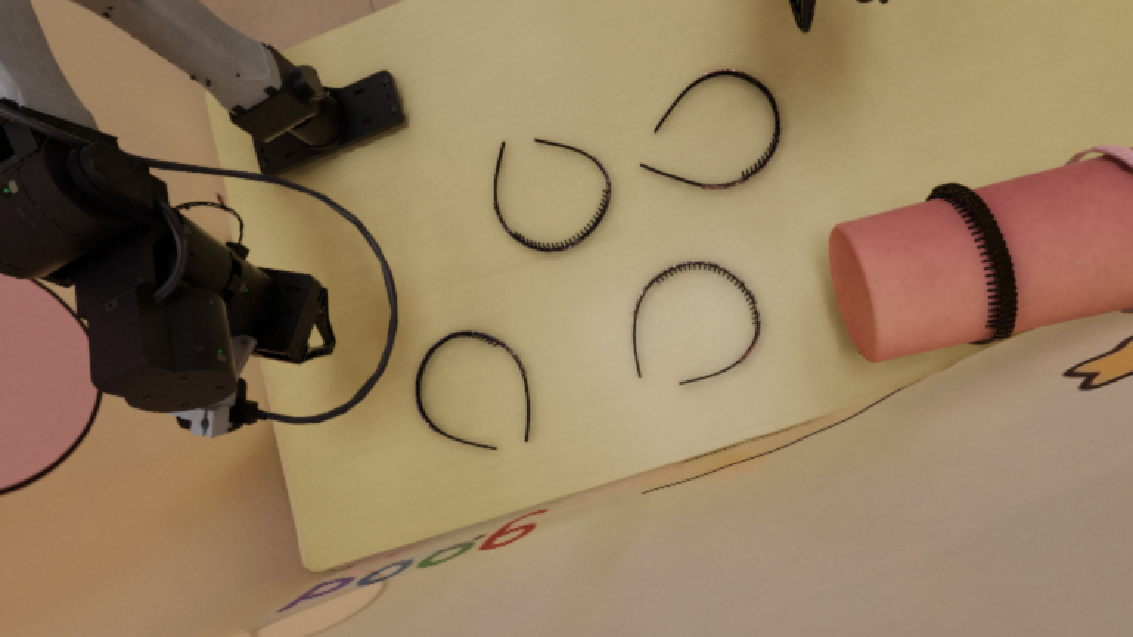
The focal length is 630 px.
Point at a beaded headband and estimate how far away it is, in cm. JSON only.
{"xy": [735, 72], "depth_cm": 69.0}
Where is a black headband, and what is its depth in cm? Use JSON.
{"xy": [1000, 255], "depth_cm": 43.9}
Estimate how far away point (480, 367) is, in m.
0.729
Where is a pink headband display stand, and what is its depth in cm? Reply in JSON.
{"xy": [908, 294], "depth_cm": 45.9}
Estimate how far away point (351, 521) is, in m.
0.743
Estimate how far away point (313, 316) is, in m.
0.492
